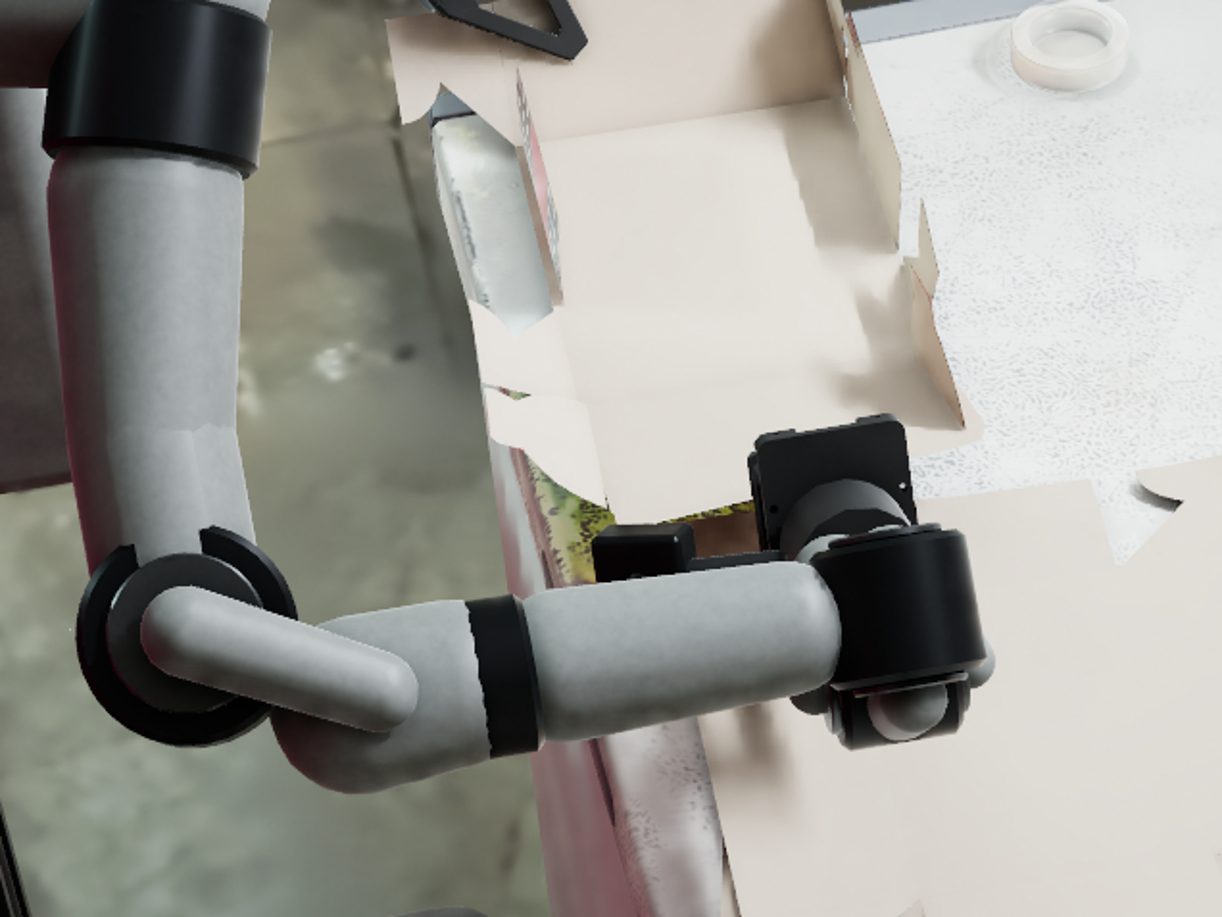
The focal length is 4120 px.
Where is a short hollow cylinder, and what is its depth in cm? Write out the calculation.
Position in the image: (1071, 62)
Endpoints: (1010, 45), (1129, 45)
Size in pixels = 1129 - 1010 = 119 px
Physical size ≈ 6.2 cm
Depth = focal length × physical size / size in pixels = 4120 × 6.2 / 119 = 214.7 cm
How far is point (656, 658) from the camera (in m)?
1.624
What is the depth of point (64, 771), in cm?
308.3
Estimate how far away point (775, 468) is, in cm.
178.3
